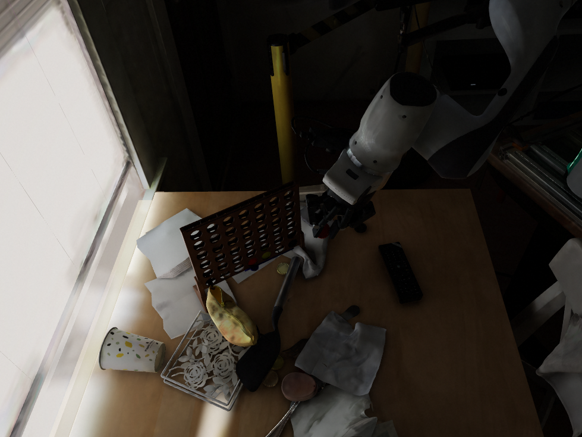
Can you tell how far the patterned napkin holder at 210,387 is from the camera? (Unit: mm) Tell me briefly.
The camera sees the patterned napkin holder at 210,387 at a depth of 910 millimetres.
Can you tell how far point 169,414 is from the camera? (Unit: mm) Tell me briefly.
The camera sees point 169,414 at a depth of 915 millimetres.
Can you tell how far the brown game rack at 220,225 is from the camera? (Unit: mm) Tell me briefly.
The camera sees the brown game rack at 220,225 at a depth of 938 millimetres.
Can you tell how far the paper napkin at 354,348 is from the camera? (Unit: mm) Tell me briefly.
The camera sees the paper napkin at 354,348 at a depth of 957 millimetres.
